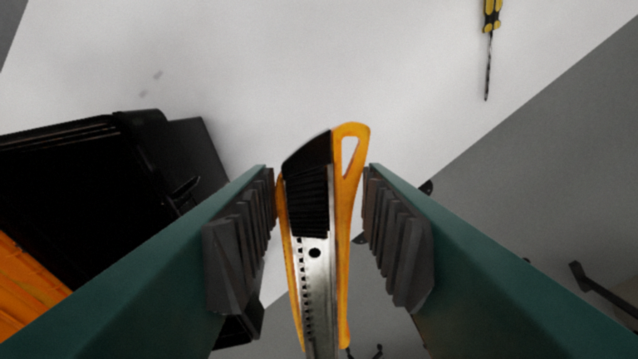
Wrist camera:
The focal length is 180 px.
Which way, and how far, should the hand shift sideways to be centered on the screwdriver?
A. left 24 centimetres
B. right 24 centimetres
B. right 24 centimetres
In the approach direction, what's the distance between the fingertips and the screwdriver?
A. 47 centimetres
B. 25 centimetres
B. 25 centimetres
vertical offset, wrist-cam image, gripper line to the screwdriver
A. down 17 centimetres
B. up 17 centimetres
B. up 17 centimetres
